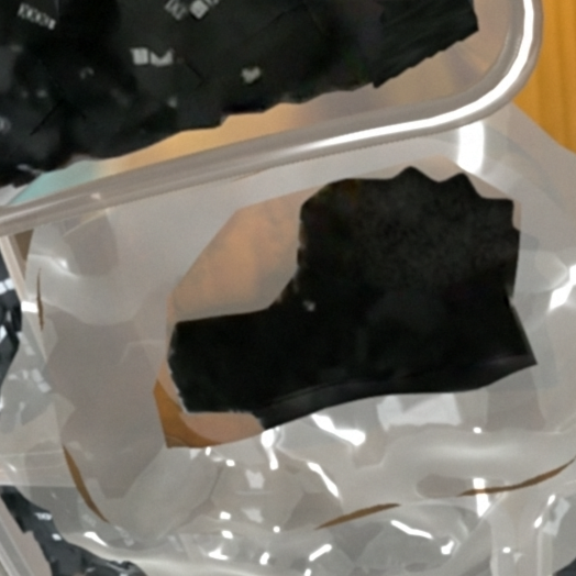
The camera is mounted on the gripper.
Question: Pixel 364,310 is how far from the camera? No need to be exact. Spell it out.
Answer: eight inches

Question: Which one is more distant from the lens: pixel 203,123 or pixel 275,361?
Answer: pixel 275,361

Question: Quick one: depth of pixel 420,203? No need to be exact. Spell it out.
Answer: eight inches

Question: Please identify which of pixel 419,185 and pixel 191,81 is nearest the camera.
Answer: pixel 191,81

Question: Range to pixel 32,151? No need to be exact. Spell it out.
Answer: seven inches

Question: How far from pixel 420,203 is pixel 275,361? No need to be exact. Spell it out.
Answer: three inches

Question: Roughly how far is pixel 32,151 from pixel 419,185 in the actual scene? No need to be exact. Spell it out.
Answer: four inches

